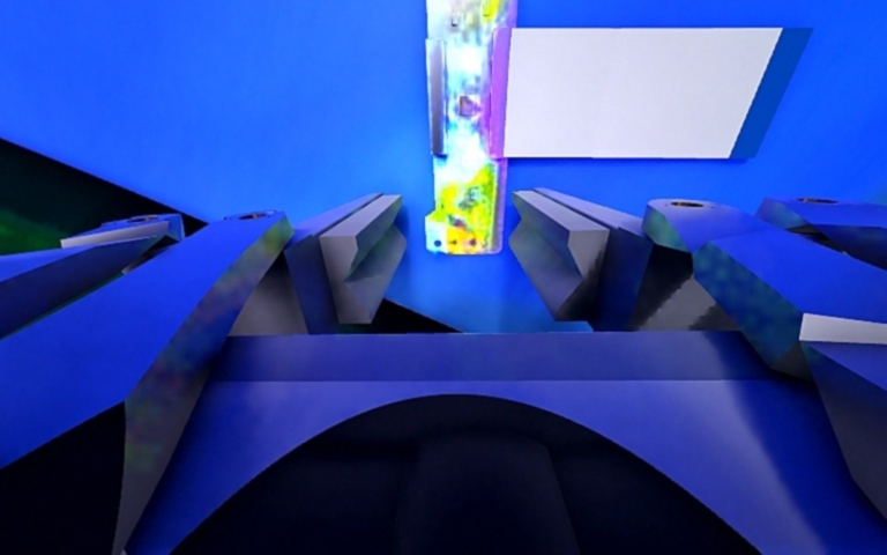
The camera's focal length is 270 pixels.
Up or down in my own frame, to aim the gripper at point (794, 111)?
Up.
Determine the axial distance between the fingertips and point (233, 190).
0.7 centimeters.
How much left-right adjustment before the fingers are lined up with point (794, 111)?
12.1 centimeters right.
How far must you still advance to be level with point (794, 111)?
0.9 centimeters.
